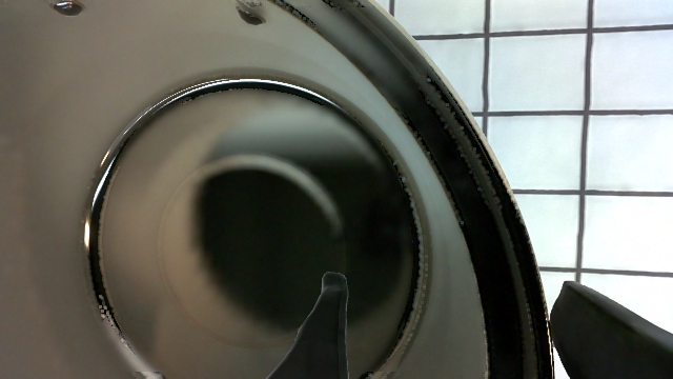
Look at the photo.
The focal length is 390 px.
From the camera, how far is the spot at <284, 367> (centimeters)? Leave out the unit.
7.0
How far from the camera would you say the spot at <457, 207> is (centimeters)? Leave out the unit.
8.5
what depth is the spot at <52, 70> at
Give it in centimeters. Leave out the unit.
15.3
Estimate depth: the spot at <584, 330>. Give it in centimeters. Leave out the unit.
10.7
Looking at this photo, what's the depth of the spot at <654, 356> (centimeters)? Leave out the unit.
8.7
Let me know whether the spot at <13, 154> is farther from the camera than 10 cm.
Yes.
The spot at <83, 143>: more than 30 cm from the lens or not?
No.
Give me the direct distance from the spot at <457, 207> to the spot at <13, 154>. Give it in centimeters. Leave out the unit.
19.2
